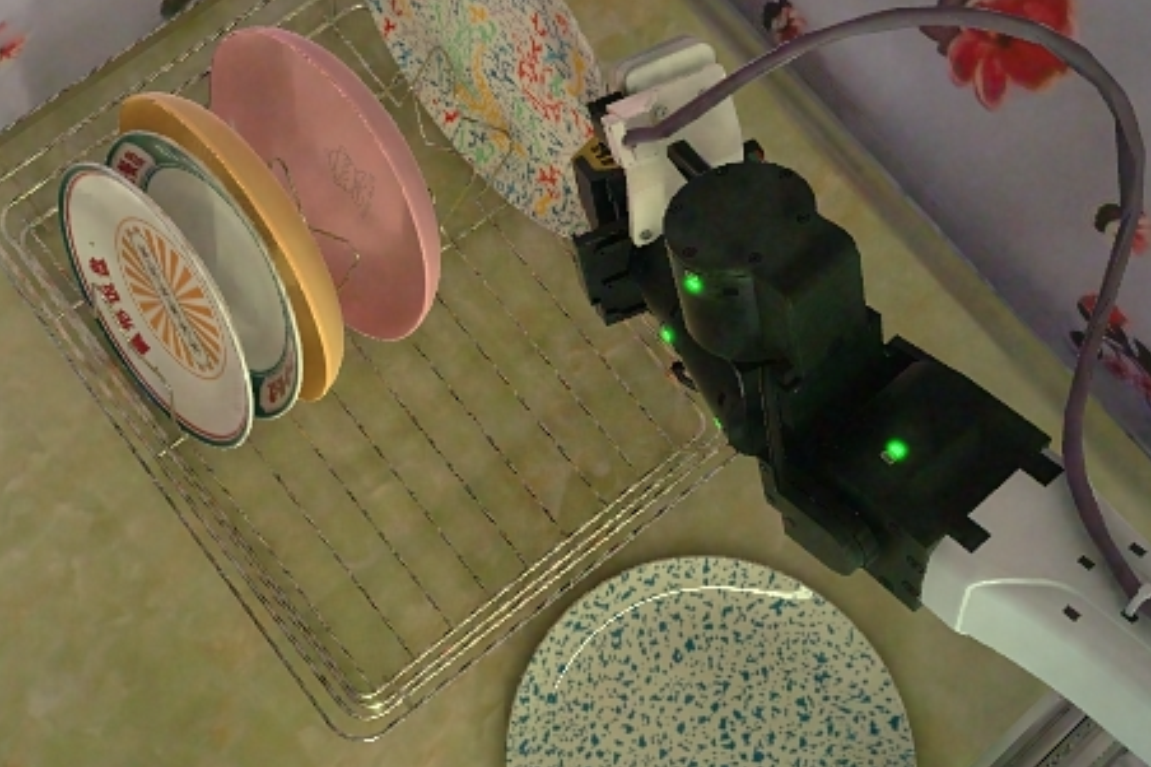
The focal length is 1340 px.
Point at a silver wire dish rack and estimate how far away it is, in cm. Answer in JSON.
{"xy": [197, 8], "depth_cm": 78.8}
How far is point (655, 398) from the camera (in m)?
0.866
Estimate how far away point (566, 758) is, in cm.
80.8
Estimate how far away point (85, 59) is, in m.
0.868
